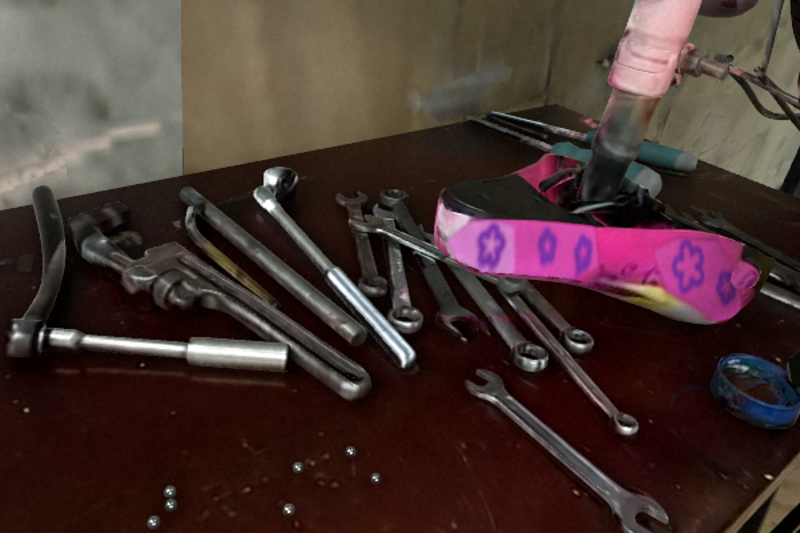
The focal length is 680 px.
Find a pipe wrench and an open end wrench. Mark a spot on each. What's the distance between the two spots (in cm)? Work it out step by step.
Pipe wrench: at (159, 271), depth ≈ 39.1 cm
Open end wrench: at (624, 516), depth ≈ 28.3 cm
Gap across the image ≈ 24.6 cm
Depth gap = 39.1 - 28.3 = 10.8 cm
Total distance = √(gap across the image² + depth gap²) = √(24.6² + 10.8²) = 26.9 cm
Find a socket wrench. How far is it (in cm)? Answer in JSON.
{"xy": [232, 352], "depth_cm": 33.2}
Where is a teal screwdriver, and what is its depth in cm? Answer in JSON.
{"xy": [652, 153], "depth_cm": 66.2}
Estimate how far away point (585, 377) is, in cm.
36.1
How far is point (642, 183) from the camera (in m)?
0.57
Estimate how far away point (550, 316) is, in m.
0.41
